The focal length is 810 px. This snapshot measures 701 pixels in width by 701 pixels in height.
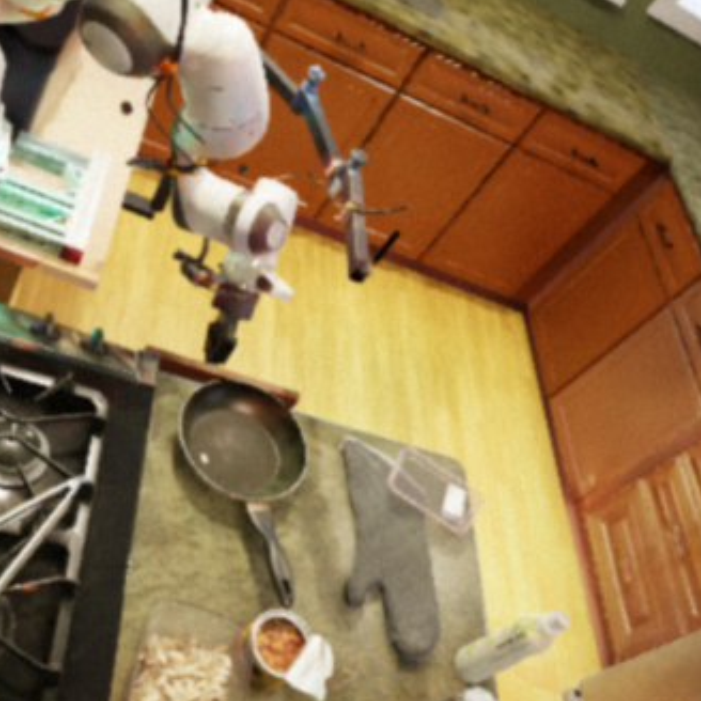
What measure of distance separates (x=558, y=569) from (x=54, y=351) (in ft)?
6.860

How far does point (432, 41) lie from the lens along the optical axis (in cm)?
247.0

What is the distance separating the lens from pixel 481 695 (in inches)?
37.78

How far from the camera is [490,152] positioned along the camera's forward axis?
2.806 m

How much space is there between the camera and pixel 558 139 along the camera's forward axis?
9.123 ft

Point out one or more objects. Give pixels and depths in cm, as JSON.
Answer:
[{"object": "clear container", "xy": [157, 622], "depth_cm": 93.3}, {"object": "frying pan", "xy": [234, 428], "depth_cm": 119.9}, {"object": "grey oven mitt", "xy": [400, 541], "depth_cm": 121.9}, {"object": "black stove grate", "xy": [56, 539], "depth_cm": 92.9}, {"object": "open can", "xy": [276, 640], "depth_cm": 97.8}]

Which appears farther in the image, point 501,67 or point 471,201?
point 471,201

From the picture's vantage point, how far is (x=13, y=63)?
1.385 metres

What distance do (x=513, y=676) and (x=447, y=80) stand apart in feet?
5.968

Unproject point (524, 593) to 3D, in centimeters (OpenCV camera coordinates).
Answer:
(55.6, 77.8, 258.1)

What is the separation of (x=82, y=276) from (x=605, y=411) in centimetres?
193.4

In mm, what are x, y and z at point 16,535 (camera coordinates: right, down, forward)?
(-390, 216, 909)

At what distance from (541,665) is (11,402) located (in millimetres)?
1950

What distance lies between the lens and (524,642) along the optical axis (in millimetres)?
1046

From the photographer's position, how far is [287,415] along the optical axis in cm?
122.5

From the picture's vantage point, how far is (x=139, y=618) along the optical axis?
955 millimetres

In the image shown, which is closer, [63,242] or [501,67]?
[63,242]

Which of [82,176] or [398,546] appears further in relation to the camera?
[82,176]
